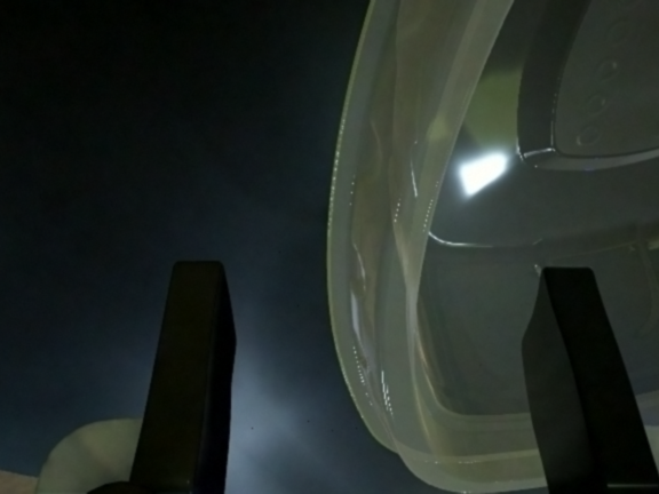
[request] Which one's further back, point 105,493 or point 32,248?
[reply] point 32,248
[request] What distance separates point 163,237 from the camera, in millimeters?
[reply] 169
[request] Seen from the camera, which is farther off, point 261,168 or point 198,360?
[reply] point 261,168
